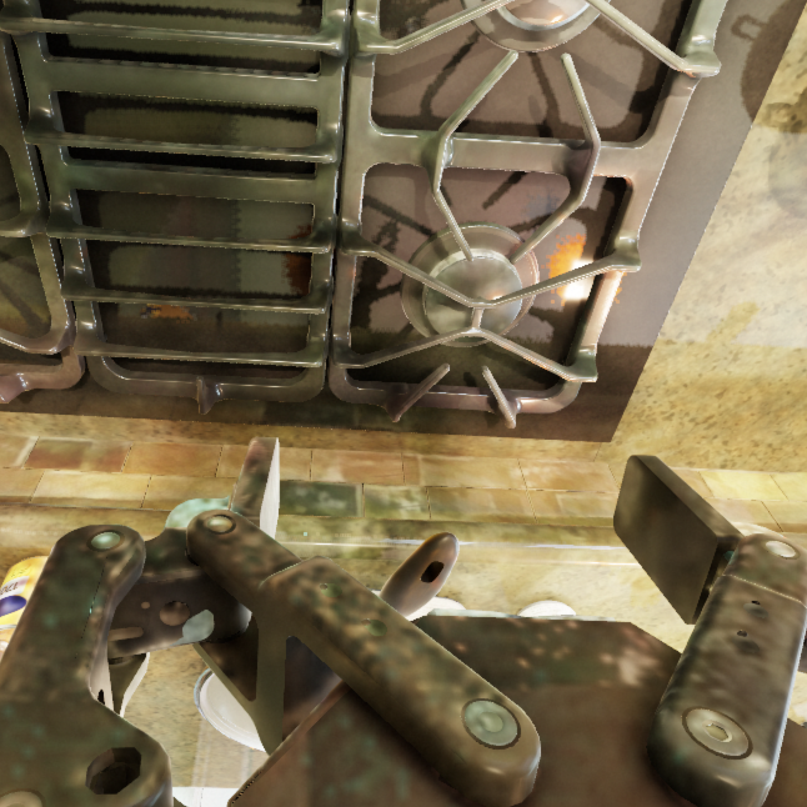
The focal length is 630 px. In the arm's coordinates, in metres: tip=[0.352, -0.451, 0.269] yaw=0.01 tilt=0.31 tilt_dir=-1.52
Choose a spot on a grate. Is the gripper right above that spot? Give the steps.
Grate: pixel (19, 10)
Where the gripper would land: (377, 117)
Error right in the image ≈ -0.222 m
Error up in the image ≈ 0.058 m
Image right, in the arm's axes = (cos(yaw), sin(yaw)) = (cos(0.01), sin(0.01)) = (1.000, 0.010)
Image up, in the arm's axes = (-sin(yaw), cos(yaw)) = (-0.010, 1.000)
Move = error right · image right + error up · image up = -0.222 · (1.000, 0.010) + 0.058 · (-0.010, 1.000) = (-0.223, 0.056) m
New position = tip + move = (0.352, -0.451) + (-0.223, 0.056) = (0.129, -0.395) m
Length of the move = √((-0.223)² + 0.056²) = 0.230 m
Lined up (within 0.02 m)? 0.230 ≥ 0.02, so no
